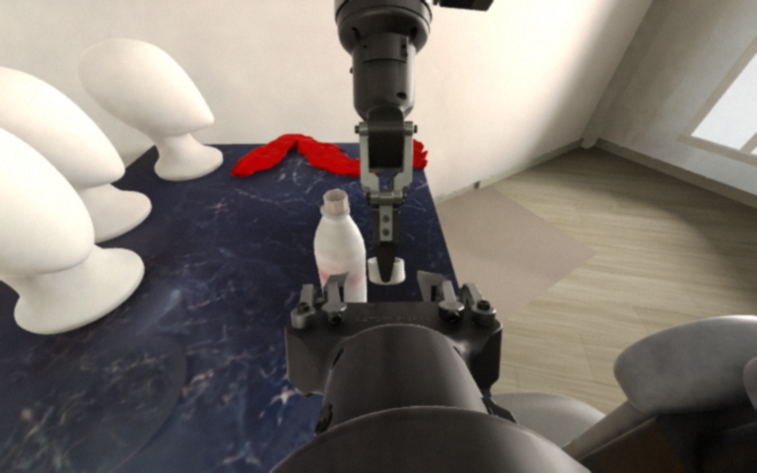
Question: How big is the sideways gap from the hand to the surface at (37, 177), and which way?
[1] left by 40.7cm [2] right by 40.7cm
Answer: 1

Question: Teleop check — nudging the hand 21cm forward, would it still be short of the surface at (37, 177)?
[1] Yes [2] No
Answer: 2

Question: What's the left-right and up-down distance between where the gripper is pointing and the surface at (445, 1)?
[1] right by 4.9cm, up by 22.0cm [2] left by 4.9cm, down by 22.0cm [3] right by 4.9cm, down by 22.0cm [4] left by 4.9cm, up by 22.0cm
Answer: 1

Question: Sideways adjustment for the surface at (10, 256)?
[1] right by 42.1cm [2] left by 42.1cm
Answer: 2

